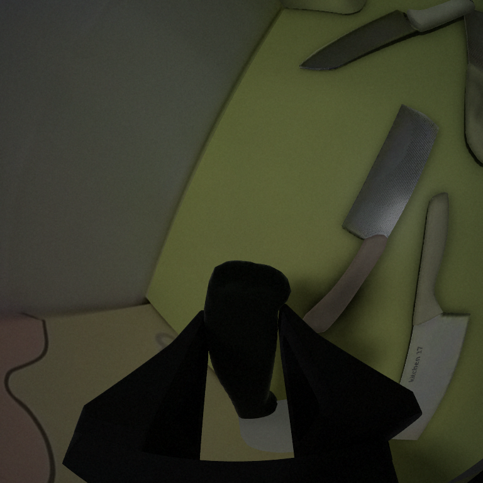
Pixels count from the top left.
The gripper's remaining advance to be level with the white handled chef knife at x=370, y=31 is 19.7 cm.
For the fingers to line up with the white handled chef knife at x=370, y=31, the hand should shift 16.5 cm to the right.
The pink handled cleaver knife at x=395, y=153 lies at roughly 19.4 cm from the camera.
The left-right offset of the pink handled cleaver knife at x=395, y=153 with respect to the end effector is 15.7 cm to the right.
